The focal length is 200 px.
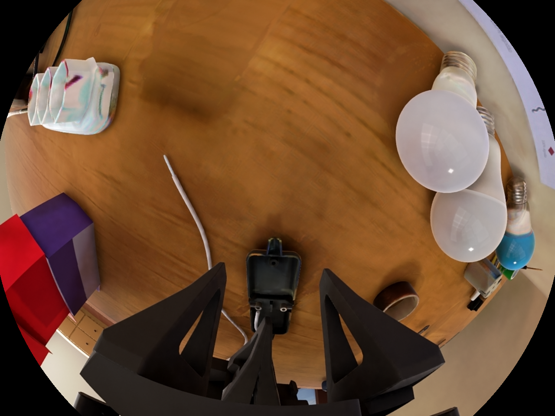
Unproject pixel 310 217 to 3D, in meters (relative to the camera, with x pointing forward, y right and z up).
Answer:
(0.119, 0.020, -0.006)

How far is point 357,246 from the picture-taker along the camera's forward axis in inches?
5.01

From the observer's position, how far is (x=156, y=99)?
0.090 m

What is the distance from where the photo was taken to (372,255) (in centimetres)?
13.0

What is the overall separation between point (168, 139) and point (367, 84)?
119 millimetres

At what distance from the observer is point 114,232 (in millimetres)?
127

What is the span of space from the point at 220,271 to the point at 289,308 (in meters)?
0.072

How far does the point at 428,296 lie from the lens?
0.155m

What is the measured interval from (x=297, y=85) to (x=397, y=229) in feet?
0.377

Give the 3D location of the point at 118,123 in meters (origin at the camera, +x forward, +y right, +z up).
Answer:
(0.094, -0.108, 0.057)

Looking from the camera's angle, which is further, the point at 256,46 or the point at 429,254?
the point at 429,254

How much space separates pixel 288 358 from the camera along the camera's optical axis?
0.195m

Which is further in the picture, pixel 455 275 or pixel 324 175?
pixel 455 275

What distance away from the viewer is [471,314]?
19.4 cm

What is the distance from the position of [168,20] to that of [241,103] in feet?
0.271

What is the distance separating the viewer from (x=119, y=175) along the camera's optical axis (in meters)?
0.108

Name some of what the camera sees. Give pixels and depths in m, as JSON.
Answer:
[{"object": "blue light bulb", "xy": [496, 250], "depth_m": 0.118}, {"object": "small white light bulb", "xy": [433, 120], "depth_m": 0.057}, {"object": "grey cylinder", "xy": [484, 271], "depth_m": 0.116}, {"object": "tape roll", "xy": [404, 308], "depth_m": 0.146}, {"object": "white wire", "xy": [193, 211], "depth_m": 0.115}, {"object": "red purple box", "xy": [70, 268], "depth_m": 0.098}]

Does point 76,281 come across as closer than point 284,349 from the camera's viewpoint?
Yes
